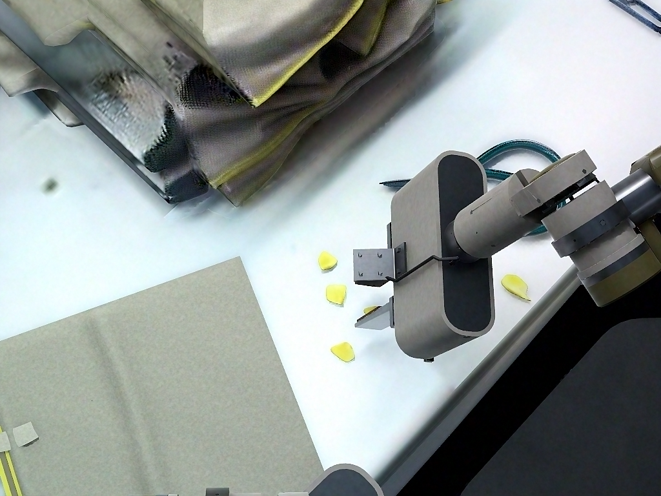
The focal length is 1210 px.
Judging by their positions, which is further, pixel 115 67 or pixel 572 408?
pixel 572 408

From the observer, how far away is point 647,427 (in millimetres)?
1500

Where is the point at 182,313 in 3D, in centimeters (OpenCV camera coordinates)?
(-13.5, 6.0, 110.4)

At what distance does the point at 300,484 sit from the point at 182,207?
11.20 inches

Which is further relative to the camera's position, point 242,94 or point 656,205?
point 242,94

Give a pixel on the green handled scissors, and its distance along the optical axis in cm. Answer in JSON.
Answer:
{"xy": [538, 147], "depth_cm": 117.2}

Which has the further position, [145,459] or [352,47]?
[352,47]

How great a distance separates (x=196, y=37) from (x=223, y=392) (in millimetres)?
314

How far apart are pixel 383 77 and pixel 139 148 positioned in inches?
10.36

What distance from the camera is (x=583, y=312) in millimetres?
1931

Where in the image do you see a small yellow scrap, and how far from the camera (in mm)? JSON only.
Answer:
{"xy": [514, 286], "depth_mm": 1132}

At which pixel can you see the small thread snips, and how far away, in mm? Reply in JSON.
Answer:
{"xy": [623, 4], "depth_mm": 1236}

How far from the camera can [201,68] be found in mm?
1074

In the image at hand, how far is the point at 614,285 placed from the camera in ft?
2.637

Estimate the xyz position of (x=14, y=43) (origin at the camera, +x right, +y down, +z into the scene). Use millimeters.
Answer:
(-297, -192, 1134)

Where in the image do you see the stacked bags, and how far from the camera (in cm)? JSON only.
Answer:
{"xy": [153, 47], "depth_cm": 108.0}

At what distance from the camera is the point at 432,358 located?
99.6 cm

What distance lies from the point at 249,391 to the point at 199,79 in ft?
0.925

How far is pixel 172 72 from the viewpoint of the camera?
1.076m

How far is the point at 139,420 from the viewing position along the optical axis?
105.9 cm

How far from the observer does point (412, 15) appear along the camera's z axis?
3.756 ft
